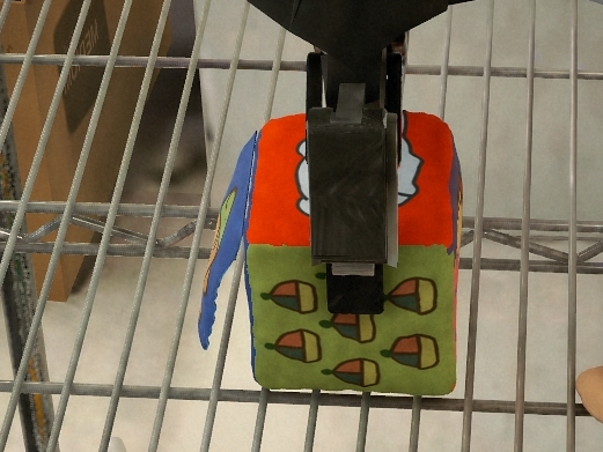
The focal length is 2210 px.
Camera-to-point (101, 63) range in metres? Just the number.
1.070
Checking: how far is point (20, 348) from my camera right now in metres? Just the number.
1.370
Estimate the camera's range to point (413, 220). Measure in metres. Just the number.
0.830
If you stretched a string from point (20, 348) straight to point (101, 63), how long would it be in metres? Just the number.
0.346
